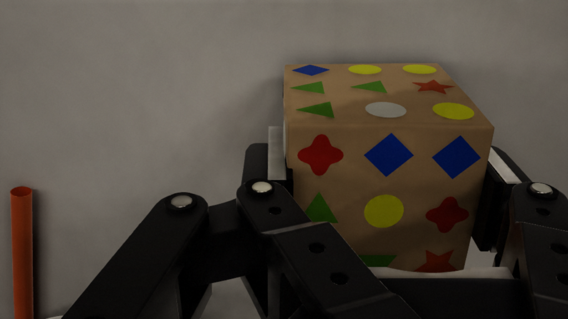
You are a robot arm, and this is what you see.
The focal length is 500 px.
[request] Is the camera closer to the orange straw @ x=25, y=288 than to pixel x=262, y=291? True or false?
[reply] False
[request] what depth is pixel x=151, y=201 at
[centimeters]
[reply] The camera is 21.4 centimeters from pixel x=151, y=201.
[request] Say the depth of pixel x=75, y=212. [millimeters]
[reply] Roughly 216 millimeters from the viewpoint.
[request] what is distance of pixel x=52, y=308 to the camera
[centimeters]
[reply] About 24.2 centimeters.
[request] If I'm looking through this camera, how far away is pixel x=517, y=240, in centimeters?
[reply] The depth is 10.2 centimeters.
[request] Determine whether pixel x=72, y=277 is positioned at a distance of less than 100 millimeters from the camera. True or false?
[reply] False
